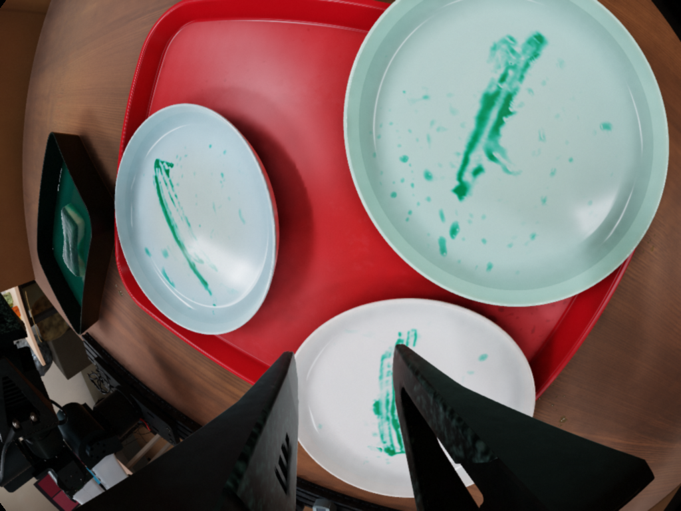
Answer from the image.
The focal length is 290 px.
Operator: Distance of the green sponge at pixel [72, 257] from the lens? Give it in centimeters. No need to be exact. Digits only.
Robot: 28
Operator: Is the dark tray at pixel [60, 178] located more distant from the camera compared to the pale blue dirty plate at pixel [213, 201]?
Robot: yes
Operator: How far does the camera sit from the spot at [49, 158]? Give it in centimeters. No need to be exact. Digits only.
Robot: 23
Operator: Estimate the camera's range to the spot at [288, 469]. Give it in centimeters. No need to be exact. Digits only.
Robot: 7
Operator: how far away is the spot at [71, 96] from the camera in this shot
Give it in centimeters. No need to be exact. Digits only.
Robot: 24
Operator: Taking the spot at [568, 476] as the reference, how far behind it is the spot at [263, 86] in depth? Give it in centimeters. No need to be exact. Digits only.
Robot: 15
